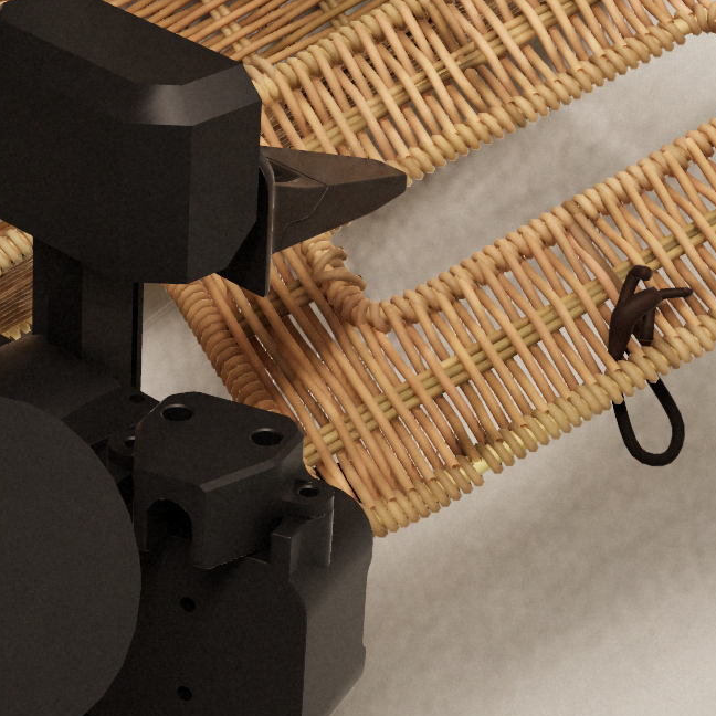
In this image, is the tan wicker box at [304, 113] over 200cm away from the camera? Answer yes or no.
No.
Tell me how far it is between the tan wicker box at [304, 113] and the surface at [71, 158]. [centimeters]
Looks like 16.7cm.
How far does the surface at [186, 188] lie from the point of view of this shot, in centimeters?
Estimated at 59.8cm.
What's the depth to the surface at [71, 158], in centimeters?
Somewhere near 60.5cm.
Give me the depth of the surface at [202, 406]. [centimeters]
The depth is 59.1cm.
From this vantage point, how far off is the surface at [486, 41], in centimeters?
The surface at [486, 41] sits about 76.2cm away.
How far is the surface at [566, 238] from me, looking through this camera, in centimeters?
Depth: 72.6cm.
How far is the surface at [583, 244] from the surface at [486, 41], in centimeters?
Around 6.6cm, point to point.
